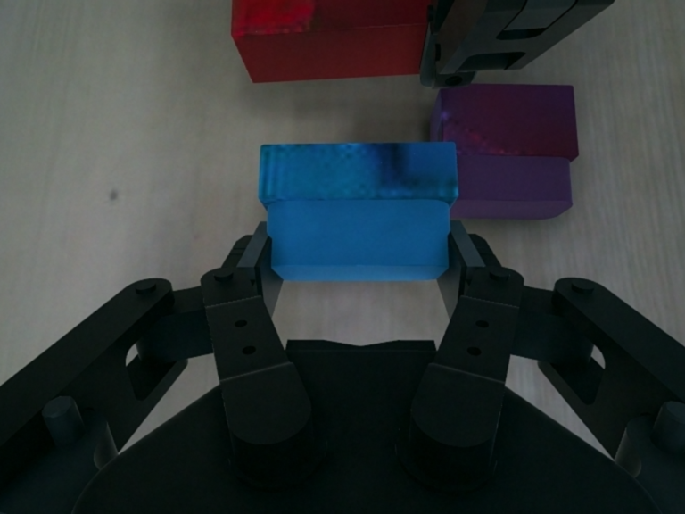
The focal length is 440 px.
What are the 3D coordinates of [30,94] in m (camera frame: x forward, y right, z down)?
(0.249, -0.175, -0.091)

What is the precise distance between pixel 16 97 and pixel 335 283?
0.684 ft

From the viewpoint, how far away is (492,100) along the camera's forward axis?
207 mm

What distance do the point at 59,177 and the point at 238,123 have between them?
0.100m

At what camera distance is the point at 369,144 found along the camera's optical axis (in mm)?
141

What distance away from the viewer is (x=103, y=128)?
0.799 feet

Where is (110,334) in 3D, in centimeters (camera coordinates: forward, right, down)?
(9.4, -4.9, 1.6)

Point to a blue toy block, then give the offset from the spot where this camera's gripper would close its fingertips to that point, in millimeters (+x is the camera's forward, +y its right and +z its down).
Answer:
(375,218), offset (-19, 4, -9)

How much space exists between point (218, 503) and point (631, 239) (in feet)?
0.773

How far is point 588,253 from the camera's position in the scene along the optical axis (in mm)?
224

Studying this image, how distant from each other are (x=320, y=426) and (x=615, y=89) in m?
0.258

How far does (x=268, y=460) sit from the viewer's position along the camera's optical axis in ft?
0.198

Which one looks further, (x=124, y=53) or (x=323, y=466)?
(x=124, y=53)

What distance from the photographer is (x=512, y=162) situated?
0.202 metres

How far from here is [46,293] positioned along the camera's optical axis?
0.739 ft

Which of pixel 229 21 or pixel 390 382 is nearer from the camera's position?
pixel 390 382

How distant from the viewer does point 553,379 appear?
111 mm

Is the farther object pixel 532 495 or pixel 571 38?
pixel 571 38
